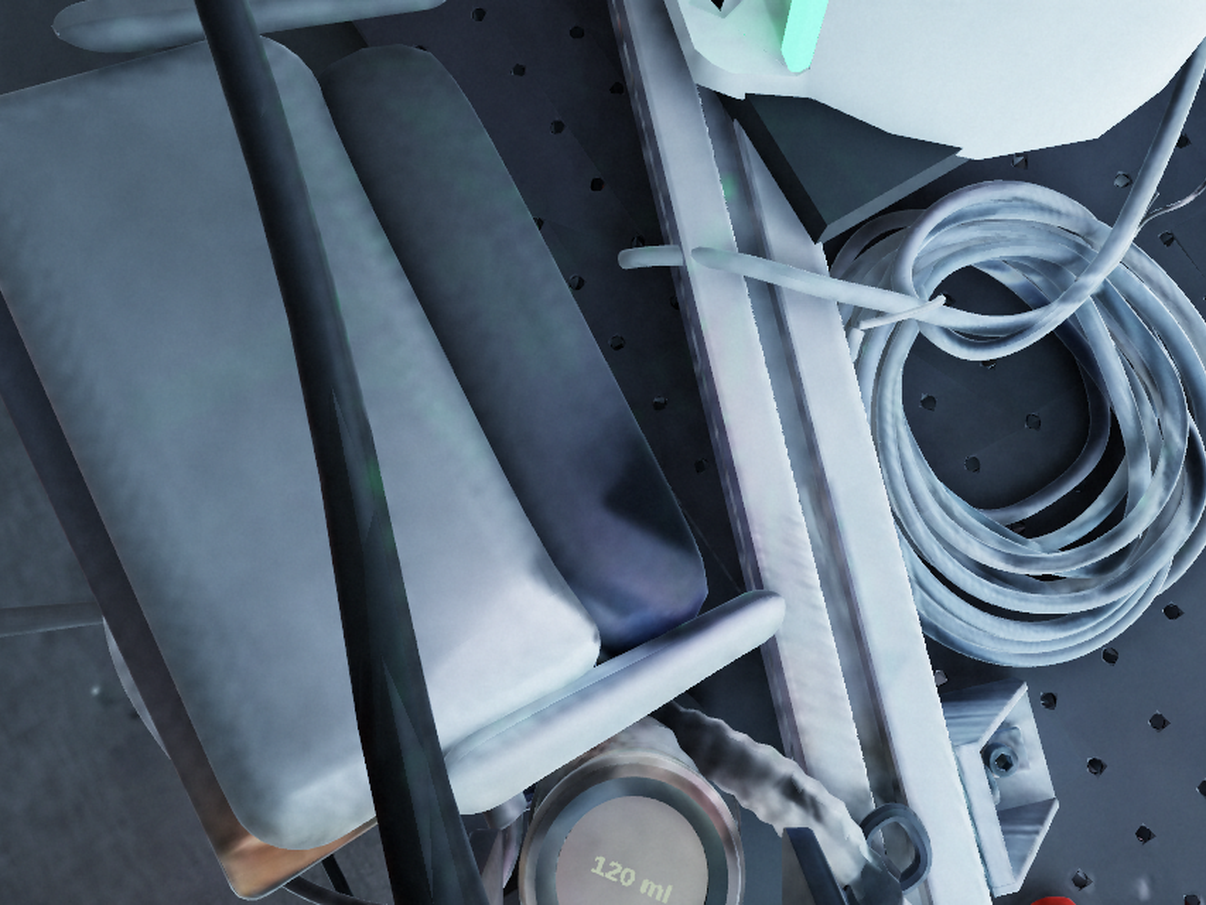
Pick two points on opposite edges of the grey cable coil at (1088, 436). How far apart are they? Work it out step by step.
Real size ≈ 13.8 cm
Endpoints: (977, 184), (1157, 593)
Apparent size = √((1157 − 977)² + (593 − 184)²) = 447 px
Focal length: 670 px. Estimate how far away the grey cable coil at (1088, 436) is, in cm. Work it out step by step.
Distance = focal length × real size ÷ apparent size = 670 × 13.8 ÷ 447 = 20.7 cm
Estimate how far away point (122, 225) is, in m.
0.145
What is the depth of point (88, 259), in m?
0.142
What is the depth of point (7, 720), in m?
1.004
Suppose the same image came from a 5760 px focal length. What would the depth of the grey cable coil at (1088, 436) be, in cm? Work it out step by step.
Distance = focal length × real size ÷ apparent size = 5760 × 13.8 ÷ 447 = 177.8 cm
